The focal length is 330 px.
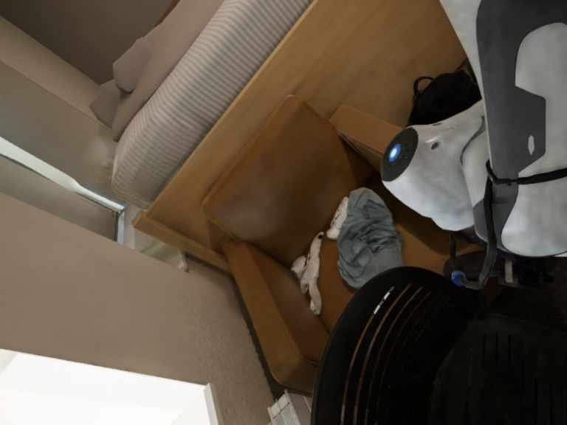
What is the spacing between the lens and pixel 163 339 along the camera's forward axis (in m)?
0.969

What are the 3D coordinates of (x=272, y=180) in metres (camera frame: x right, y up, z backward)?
(-0.041, 0.122, -1.252)

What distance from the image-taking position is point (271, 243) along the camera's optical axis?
132.7 cm

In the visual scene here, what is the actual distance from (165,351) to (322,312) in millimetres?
542

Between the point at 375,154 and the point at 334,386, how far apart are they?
0.729 metres

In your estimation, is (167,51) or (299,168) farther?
(167,51)

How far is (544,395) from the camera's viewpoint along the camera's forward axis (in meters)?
0.702

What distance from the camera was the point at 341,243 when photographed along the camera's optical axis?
1.185 meters

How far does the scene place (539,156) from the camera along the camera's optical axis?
236mm

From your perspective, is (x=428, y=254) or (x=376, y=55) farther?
(x=376, y=55)

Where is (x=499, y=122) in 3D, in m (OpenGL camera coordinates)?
(0.150, 0.063, -0.229)

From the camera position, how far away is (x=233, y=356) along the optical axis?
44.83 inches

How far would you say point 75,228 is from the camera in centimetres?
109.8

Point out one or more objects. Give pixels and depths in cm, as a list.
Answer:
- black chair (461,330): 72.6 cm
- blue-grey cloth (368,255): 108.7 cm

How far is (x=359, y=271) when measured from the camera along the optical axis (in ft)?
3.591

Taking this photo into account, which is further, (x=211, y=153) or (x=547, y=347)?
(x=211, y=153)

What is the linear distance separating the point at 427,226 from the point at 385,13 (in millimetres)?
895

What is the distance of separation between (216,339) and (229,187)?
55.2 cm
